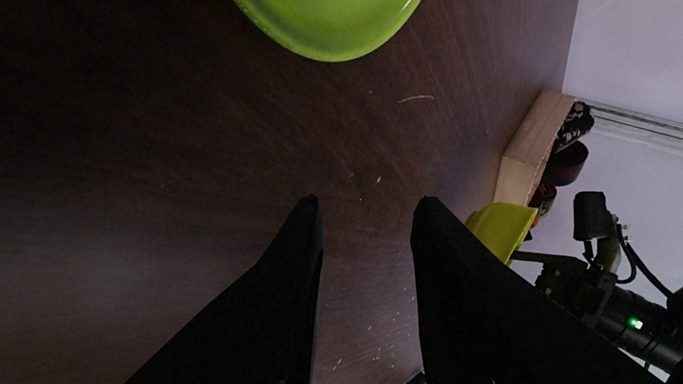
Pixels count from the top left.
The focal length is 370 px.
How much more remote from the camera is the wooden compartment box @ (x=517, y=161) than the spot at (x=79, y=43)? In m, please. 0.480
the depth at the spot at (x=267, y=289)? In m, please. 0.062
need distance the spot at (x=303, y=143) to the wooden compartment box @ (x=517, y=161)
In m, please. 0.489
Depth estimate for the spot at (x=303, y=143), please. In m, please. 0.175
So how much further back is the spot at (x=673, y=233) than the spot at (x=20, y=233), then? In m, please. 0.713
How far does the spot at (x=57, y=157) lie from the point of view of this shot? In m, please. 0.096
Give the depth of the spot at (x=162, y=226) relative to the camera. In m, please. 0.130
